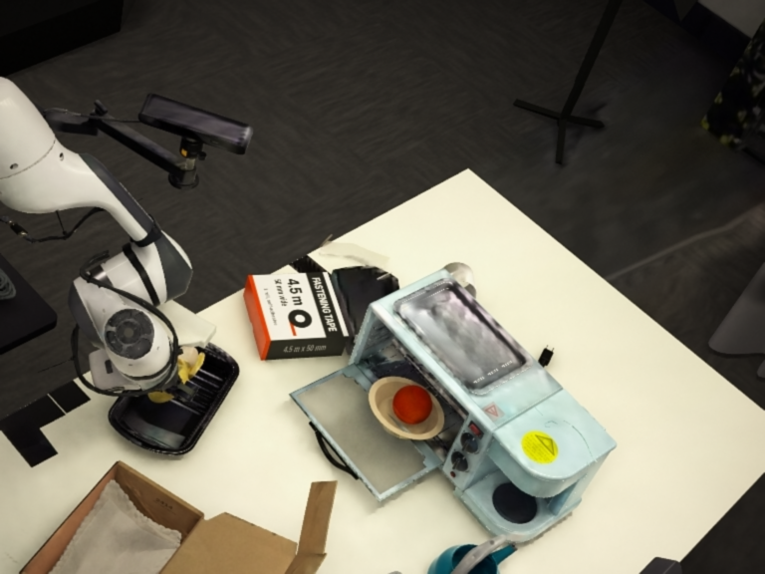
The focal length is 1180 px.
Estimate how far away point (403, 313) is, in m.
2.03
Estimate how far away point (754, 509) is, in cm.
323.5
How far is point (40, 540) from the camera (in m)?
1.79
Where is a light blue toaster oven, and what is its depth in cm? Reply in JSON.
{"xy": [539, 447], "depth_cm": 189.1}
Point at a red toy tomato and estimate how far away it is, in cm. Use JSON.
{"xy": [408, 398], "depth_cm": 202.4}
